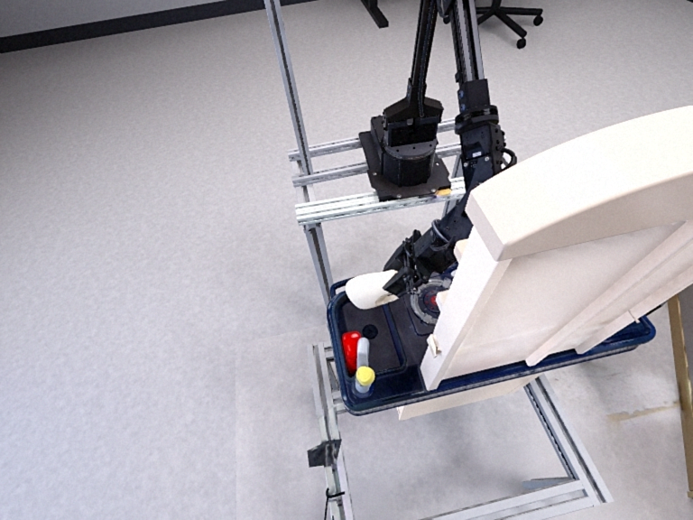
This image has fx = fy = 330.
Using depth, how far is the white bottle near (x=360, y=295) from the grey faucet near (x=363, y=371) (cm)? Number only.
10.4

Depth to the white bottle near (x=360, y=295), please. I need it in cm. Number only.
46.3

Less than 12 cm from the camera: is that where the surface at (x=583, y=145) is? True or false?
False

